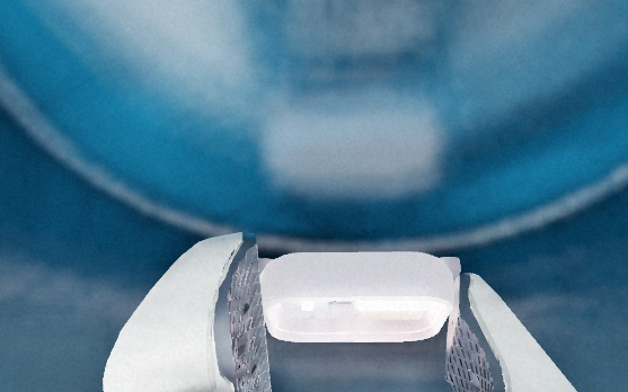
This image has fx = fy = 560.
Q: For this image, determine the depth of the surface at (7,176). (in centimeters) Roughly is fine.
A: I'd estimate 12 centimeters.
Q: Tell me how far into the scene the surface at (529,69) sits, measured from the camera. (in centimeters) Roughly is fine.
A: The surface at (529,69) sits about 11 centimeters away.
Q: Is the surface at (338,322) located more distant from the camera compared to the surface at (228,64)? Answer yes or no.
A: yes
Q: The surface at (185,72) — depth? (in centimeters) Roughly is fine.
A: About 12 centimeters.
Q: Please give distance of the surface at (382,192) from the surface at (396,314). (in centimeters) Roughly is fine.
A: 3 centimeters
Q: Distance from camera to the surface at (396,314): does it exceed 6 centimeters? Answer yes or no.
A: yes
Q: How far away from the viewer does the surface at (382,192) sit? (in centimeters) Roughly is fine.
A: The camera is 15 centimeters from the surface at (382,192).
